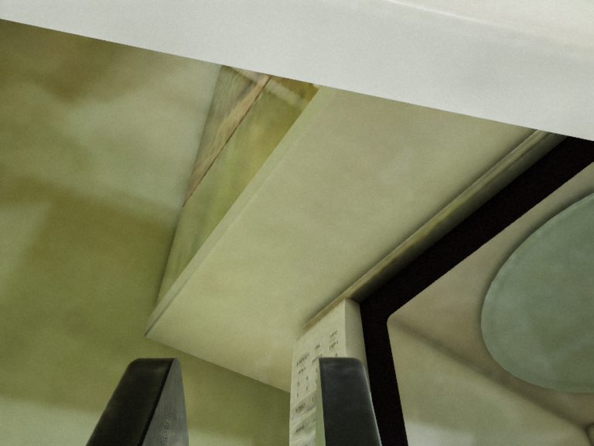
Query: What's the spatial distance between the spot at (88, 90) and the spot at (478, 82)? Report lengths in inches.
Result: 36.2 inches
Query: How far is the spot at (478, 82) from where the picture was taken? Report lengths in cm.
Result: 11.6 centimetres
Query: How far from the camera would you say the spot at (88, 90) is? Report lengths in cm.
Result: 91.7 centimetres
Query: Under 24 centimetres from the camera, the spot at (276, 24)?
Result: yes
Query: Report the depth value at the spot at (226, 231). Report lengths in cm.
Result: 54.0 centimetres
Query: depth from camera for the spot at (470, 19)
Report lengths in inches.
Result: 4.3 inches
